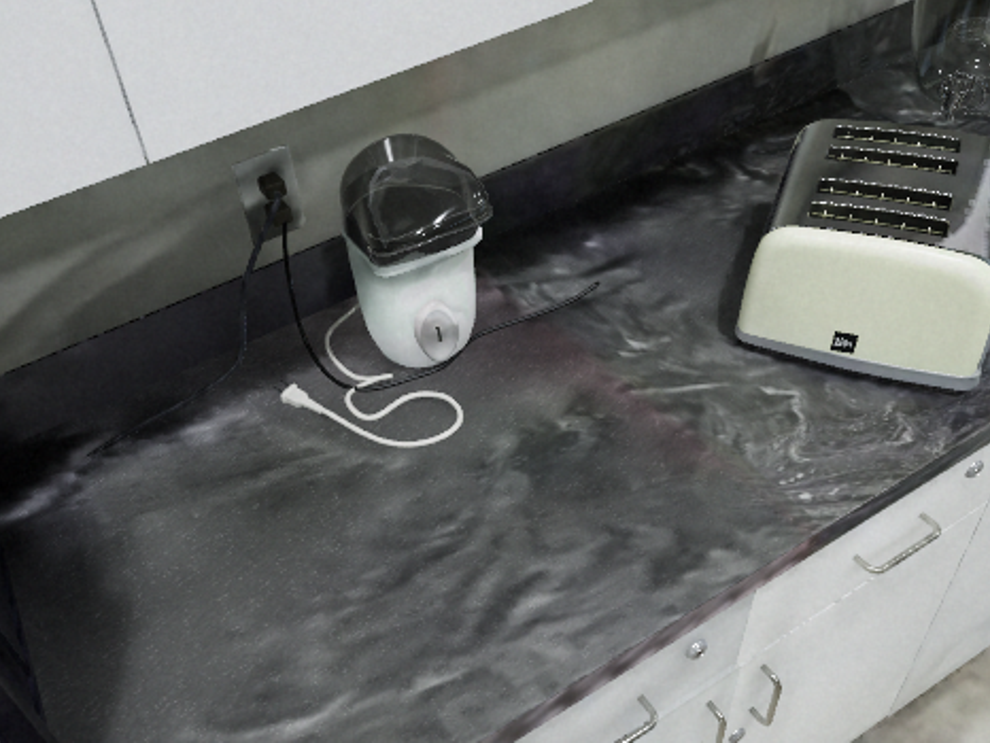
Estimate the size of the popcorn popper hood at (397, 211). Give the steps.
Physical size ≈ 14.8 cm
Opposite edges: (359, 250), (454, 155)
Apparent size = sqrt((454 - 359)^2 + (250 - 155)^2) = 134 px
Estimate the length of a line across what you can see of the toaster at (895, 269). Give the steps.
Physical size ≈ 30.2 cm
Opposite edges: (869, 373), (931, 127)
Apparent size = sqrt((931 - 869)^2 + (373 - 127)^2) = 254 px
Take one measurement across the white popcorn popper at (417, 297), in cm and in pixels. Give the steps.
Physical size ≈ 13.8 cm
Opposite edges: (359, 297), (475, 297)
Apparent size = 475 - 359 = 116 px
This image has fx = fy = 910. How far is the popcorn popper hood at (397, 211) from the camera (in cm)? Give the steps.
Depth = focal length * physical size / apparent size = 910 * 14.8 / 134 = 100.5 cm
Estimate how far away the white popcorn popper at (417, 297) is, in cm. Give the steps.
Depth = focal length * physical size / apparent size = 910 * 13.8 / 116 = 108.3 cm
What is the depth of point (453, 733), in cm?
77.6
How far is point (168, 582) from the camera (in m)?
0.93
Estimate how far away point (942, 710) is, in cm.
152.6
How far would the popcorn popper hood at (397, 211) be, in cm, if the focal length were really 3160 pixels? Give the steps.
Depth = focal length * physical size / apparent size = 3160 * 14.8 / 134 = 349.0 cm
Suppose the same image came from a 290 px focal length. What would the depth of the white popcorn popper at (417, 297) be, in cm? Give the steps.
Depth = focal length * physical size / apparent size = 290 * 13.8 / 116 = 34.5 cm
